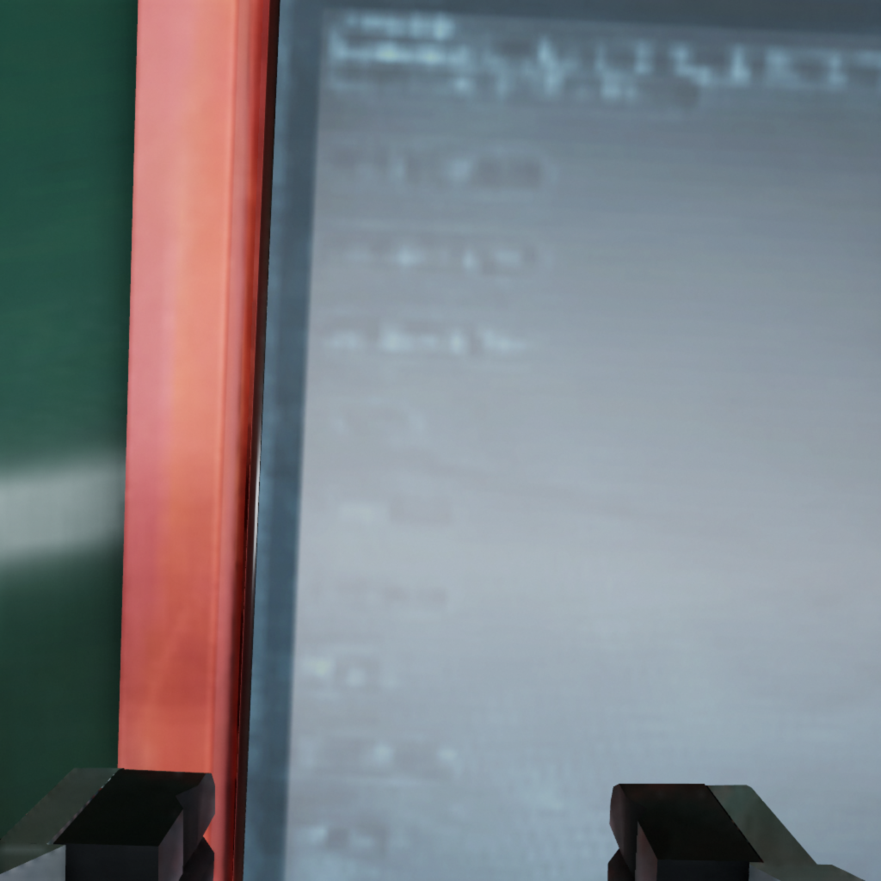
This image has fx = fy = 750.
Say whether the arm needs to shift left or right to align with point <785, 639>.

Right.

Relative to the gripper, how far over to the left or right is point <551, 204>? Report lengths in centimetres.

Right 2.6 cm.

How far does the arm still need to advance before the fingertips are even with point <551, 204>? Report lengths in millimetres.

68 mm.

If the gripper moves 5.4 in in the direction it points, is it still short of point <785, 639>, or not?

No.

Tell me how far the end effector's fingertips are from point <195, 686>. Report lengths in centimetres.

7.5 cm.

